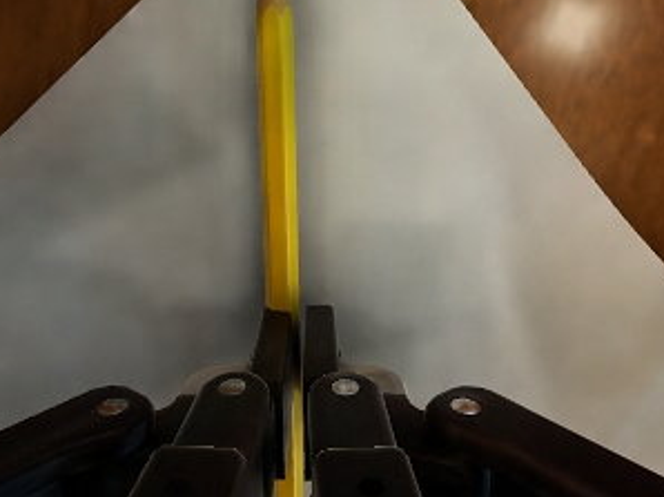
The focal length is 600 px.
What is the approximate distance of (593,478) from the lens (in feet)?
0.255

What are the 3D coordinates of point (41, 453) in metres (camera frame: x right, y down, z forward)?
(-0.040, 0.028, 0.082)

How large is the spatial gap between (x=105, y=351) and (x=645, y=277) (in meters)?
0.133

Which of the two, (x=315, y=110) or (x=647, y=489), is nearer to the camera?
(x=647, y=489)

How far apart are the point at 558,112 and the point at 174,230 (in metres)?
0.095

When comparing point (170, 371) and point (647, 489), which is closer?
point (647, 489)

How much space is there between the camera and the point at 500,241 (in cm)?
14.5

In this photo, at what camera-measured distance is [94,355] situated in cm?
15.4

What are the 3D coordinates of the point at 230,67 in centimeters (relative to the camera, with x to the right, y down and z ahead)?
(-2.3, -4.1, 13.4)

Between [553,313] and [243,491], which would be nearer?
[243,491]

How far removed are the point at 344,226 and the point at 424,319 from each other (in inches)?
1.25

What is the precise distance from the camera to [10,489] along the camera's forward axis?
0.256ft

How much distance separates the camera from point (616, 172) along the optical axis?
0.469 ft

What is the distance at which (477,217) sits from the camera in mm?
144

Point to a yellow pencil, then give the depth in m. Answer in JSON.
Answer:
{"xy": [268, 32], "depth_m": 0.119}

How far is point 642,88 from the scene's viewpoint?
137mm

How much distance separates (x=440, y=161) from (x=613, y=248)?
4.6 cm

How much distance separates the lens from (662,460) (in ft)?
0.494
